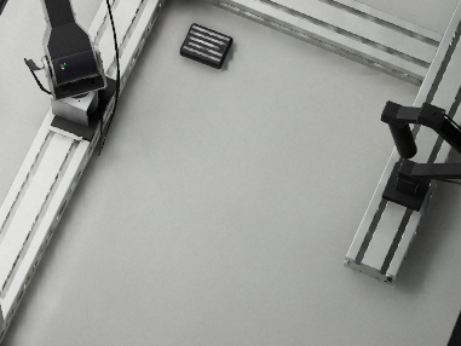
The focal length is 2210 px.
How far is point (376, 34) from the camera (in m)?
3.368
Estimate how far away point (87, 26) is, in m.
3.384
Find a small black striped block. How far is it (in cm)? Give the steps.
Location: (218, 48)
Edges: (185, 38), (227, 54)
Apparent size = sqrt((227 - 185)^2 + (54 - 38)^2) = 45 px
True size: about 7.0 cm
Depth = focal length * true size / apparent size = 2210 * 7.0 / 45 = 343.8 cm
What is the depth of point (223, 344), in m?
3.209
